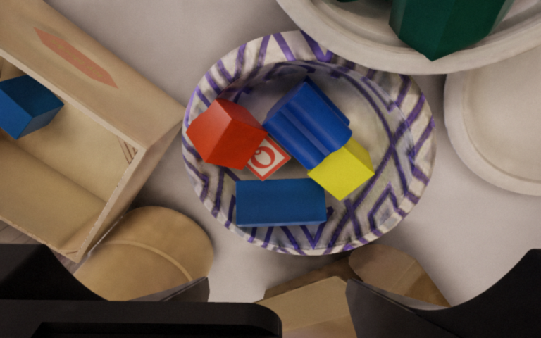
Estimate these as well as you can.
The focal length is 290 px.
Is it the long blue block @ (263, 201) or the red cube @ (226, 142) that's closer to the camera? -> the red cube
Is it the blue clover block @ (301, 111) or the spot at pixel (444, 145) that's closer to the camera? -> the blue clover block @ (301, 111)
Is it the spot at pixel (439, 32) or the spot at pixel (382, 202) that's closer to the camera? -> the spot at pixel (439, 32)
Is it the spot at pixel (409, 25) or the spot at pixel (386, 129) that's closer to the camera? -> the spot at pixel (409, 25)
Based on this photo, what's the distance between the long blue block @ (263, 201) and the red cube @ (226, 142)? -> approximately 53 mm
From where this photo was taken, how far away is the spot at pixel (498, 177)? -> approximately 182 mm
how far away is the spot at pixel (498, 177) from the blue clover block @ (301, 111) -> approximately 132 mm
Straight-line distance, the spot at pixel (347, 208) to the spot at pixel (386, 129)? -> approximately 64 mm
